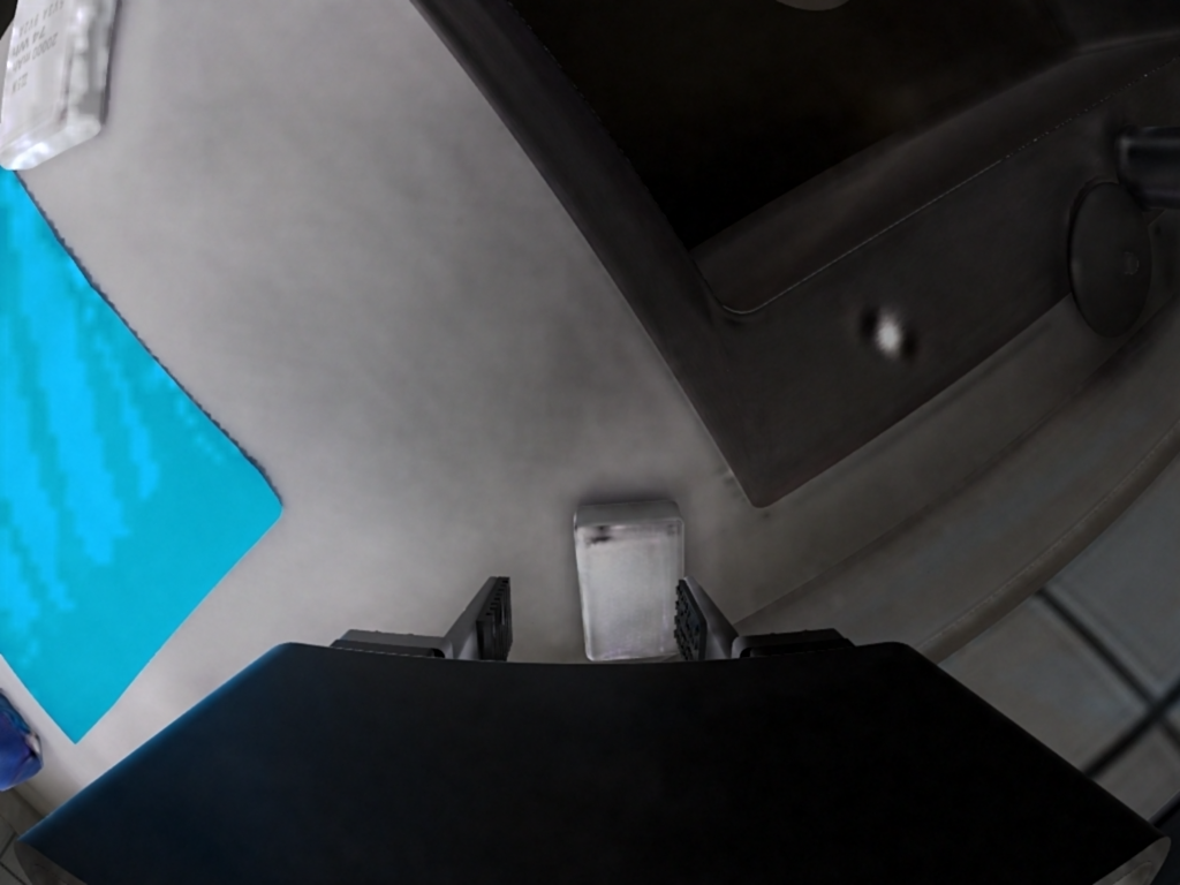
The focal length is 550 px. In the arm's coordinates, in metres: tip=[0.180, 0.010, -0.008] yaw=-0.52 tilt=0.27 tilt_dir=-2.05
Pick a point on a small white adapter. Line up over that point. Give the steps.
Small white adapter: pixel (607, 547)
Where the gripper would land: (590, 566)
Error right in the picture ≈ 0.007 m
Error up in the picture ≈ 0.008 m
Picture right, in the arm's axes = (cos(yaw), sin(yaw)) = (cos(-0.52), sin(-0.52)) = (0.868, -0.497)
Picture up, in the arm's axes = (-sin(yaw), cos(yaw)) = (0.497, 0.868)
Move = error right · picture right + error up · picture up = 0.007 · (0.868, -0.497) + 0.008 · (0.497, 0.868) = (0.010, 0.003) m
New position = tip + move = (0.180, 0.010) + (0.010, 0.003) = (0.190, 0.013) m
Length of the move = √(0.010² + 0.003²) = 0.010 m
Lined up before moving (within 0.02 m)? 0.010 < 0.02, so yes
